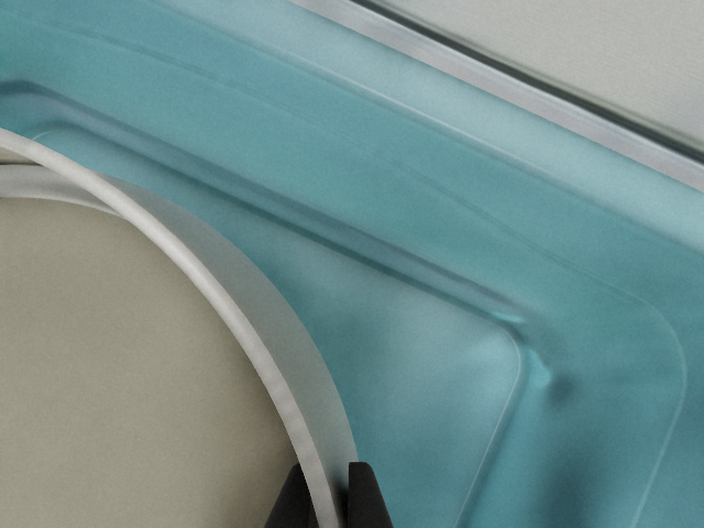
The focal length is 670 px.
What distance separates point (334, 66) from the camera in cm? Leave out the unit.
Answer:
15.7
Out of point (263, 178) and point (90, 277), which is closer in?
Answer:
point (90, 277)
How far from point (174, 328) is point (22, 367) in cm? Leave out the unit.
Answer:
3.4
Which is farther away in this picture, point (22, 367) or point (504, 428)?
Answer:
point (504, 428)
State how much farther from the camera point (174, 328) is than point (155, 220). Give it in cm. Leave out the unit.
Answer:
4.0
